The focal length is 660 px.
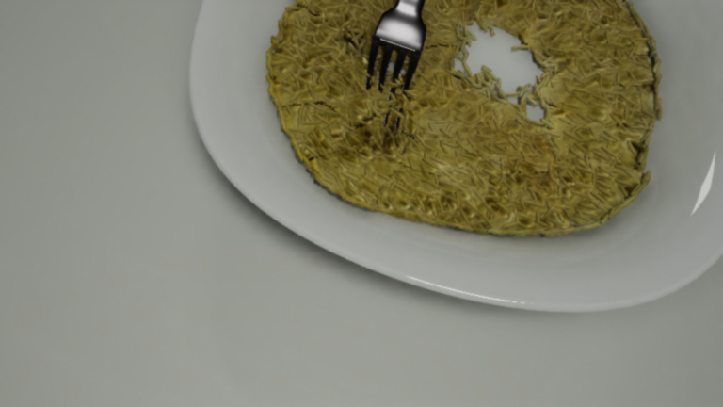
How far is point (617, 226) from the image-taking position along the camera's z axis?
22.7 cm

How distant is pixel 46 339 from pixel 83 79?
0.106m

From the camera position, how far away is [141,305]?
0.747ft

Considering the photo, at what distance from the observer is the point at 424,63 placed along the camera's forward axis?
0.900ft

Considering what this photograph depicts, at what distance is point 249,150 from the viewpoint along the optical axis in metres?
0.217

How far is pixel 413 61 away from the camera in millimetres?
269

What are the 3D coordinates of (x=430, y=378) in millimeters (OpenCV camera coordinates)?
(24, 60, 225)

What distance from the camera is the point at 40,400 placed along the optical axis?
0.695ft

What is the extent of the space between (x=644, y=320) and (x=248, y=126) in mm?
159

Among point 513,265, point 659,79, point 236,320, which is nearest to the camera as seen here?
point 513,265

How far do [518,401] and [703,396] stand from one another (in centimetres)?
6.7

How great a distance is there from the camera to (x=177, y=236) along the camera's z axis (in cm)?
24.0

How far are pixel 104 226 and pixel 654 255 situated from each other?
19.0 centimetres

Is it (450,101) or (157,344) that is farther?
(450,101)

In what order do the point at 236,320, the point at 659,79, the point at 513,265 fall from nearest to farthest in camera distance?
the point at 513,265
the point at 236,320
the point at 659,79

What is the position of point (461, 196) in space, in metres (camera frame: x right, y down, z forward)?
(0.035, -0.002, 0.231)

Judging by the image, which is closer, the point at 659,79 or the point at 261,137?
the point at 261,137

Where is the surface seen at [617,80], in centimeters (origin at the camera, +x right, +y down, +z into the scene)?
(10.4, -5.0, 26.5)

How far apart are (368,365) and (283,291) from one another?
4.0cm

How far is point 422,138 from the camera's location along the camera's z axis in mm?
254

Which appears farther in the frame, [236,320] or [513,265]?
[236,320]

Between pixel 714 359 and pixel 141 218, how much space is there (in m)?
0.214

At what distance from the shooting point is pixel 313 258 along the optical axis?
24.0cm
